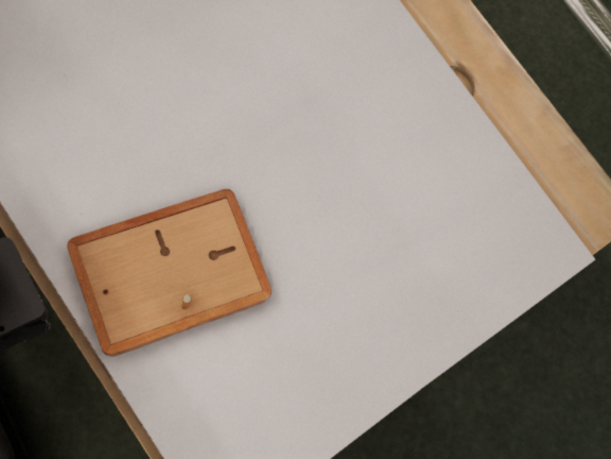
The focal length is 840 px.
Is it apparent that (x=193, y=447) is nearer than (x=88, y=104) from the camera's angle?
Yes

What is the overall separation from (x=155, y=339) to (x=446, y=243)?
1.058ft

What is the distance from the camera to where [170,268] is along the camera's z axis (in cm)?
81.8

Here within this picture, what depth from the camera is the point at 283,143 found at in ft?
2.95

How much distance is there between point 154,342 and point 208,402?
0.08 m

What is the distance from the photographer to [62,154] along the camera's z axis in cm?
85.3

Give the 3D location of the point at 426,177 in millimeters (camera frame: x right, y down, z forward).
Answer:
(133, -56, 918)

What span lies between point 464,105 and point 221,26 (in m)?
0.29

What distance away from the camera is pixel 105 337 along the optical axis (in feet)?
2.58

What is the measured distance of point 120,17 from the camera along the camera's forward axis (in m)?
0.91

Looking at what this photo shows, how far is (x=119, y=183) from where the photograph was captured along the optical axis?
2.805 feet

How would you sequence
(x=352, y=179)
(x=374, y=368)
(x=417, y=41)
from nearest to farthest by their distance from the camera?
1. (x=374, y=368)
2. (x=352, y=179)
3. (x=417, y=41)

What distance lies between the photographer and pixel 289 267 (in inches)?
33.89

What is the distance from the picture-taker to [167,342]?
0.82 meters

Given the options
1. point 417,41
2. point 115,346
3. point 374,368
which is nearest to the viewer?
point 115,346

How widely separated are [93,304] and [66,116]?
0.20 meters

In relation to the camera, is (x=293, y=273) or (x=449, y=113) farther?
(x=449, y=113)

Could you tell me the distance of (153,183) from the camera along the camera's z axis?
2.825 ft

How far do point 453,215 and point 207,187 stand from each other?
10.48 inches

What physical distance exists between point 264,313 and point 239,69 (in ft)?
0.89

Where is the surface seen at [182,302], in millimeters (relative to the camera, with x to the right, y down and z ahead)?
(-114, 67, 780)

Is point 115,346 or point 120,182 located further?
point 120,182

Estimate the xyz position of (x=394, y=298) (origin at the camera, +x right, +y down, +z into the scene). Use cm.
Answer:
(9.2, 7.1, 87.1)
